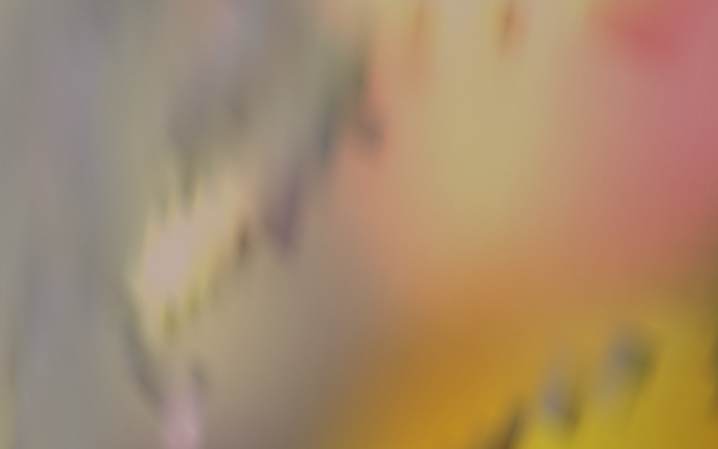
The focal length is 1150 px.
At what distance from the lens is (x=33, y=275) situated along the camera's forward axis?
0.034 metres

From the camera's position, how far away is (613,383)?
0.084ft

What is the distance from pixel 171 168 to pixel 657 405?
0.043ft

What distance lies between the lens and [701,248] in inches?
1.00

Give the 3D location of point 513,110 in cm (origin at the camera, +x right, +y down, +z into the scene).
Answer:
(0.3, -0.2, 2.6)

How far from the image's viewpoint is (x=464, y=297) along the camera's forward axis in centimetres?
2.6

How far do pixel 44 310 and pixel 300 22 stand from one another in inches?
0.50

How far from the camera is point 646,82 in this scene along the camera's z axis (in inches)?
1.00

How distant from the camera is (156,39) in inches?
1.15

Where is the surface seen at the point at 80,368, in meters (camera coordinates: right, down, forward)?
(-0.008, 0.004, 0.033)

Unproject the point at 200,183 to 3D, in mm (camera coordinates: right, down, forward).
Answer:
(-4, -1, 29)

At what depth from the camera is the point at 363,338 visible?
0.088 ft

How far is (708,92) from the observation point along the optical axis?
0.025 meters

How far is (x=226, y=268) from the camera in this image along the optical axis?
0.094 ft
